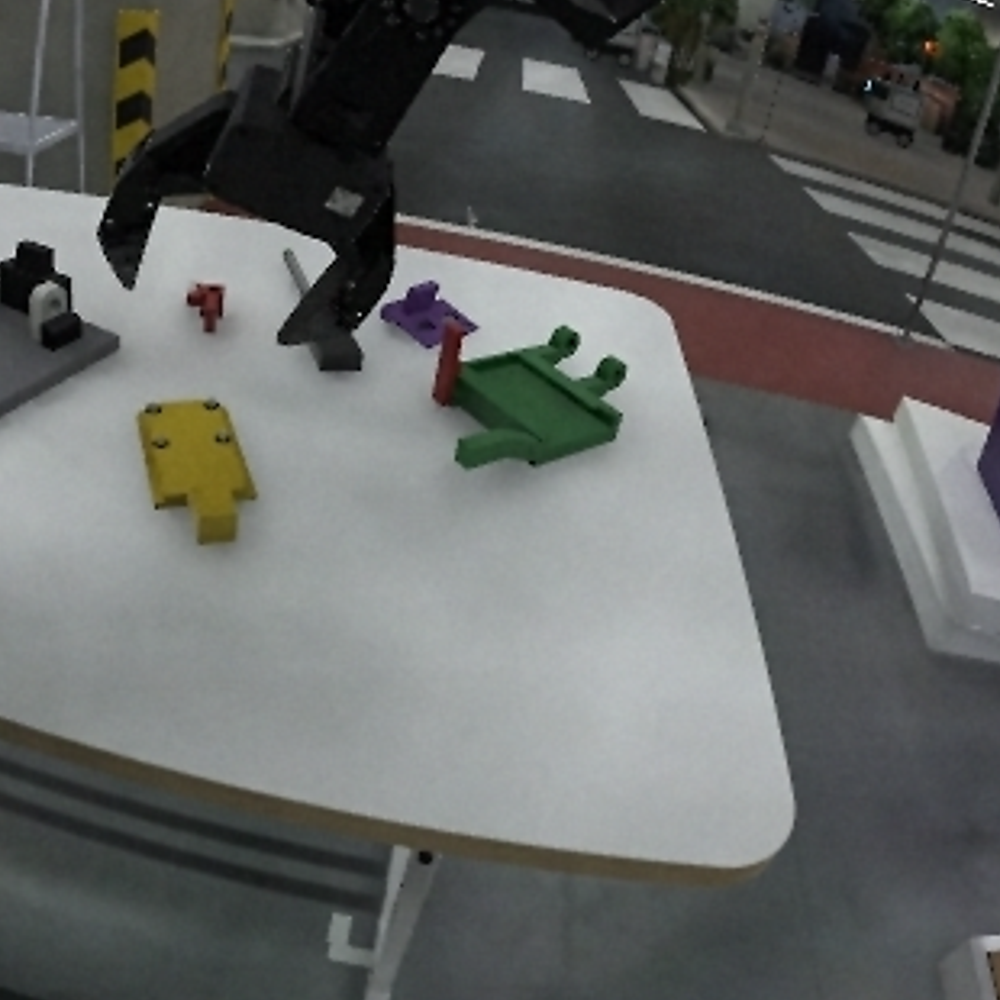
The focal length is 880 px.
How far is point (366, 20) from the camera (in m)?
0.30
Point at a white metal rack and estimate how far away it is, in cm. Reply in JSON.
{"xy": [4, 137], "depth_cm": 209.7}
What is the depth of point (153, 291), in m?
0.67
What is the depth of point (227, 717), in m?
0.34
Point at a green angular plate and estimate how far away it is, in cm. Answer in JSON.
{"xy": [524, 424], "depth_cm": 53.5}
